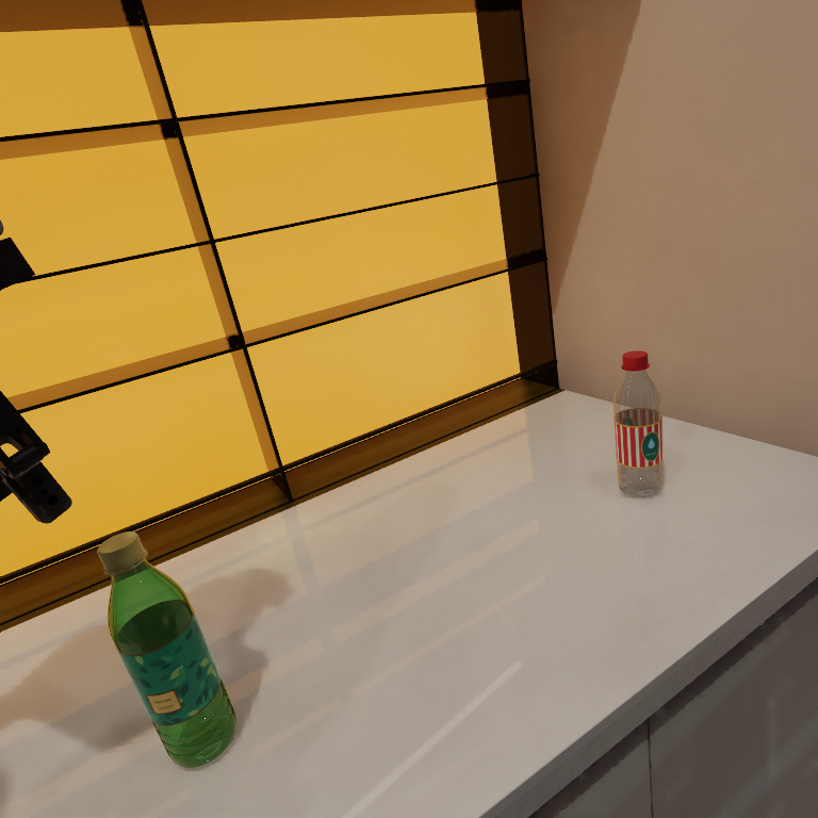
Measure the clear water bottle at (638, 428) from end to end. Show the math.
True size ~ 19.7 cm
Opposite edges: (635, 350), (641, 497)
Apparent size = sqrt((641 - 635)**2 + (497 - 350)**2) = 147 px
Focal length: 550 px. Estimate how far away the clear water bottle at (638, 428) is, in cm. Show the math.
Distance from the camera = focal length * true size / apparent size = 550 * 19.7 / 147 = 73.7 cm
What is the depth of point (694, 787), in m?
0.602
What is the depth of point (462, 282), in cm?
98.3
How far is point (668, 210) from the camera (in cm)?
81.8
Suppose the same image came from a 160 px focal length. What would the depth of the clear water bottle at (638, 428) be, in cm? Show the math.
Distance from the camera = focal length * true size / apparent size = 160 * 19.7 / 147 = 21.4 cm
